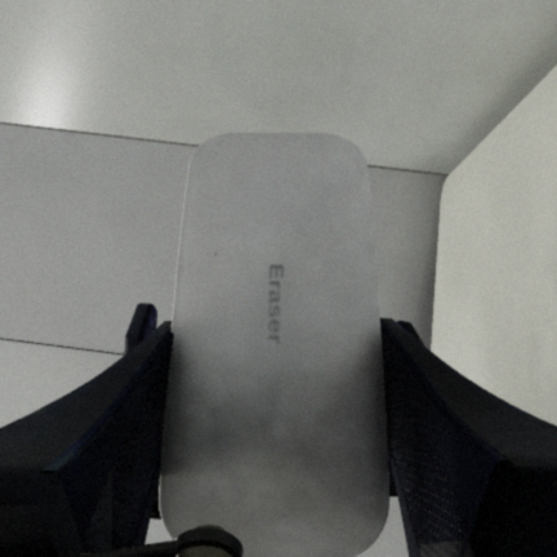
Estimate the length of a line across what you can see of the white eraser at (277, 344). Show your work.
True span: about 5.8 cm
Endpoints: (172, 344), (381, 344)
Span in pixels = 381 - 172 = 209 px
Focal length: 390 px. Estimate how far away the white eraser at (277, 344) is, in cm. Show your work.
Depth = focal length * true span / span in pixels = 390 * 5.8 / 209 = 10.8 cm
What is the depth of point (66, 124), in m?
0.666
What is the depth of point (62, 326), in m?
0.736
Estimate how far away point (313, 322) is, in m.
0.107
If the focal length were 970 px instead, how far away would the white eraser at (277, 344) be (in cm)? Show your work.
Depth = focal length * true span / span in pixels = 970 * 5.8 / 209 = 26.9 cm
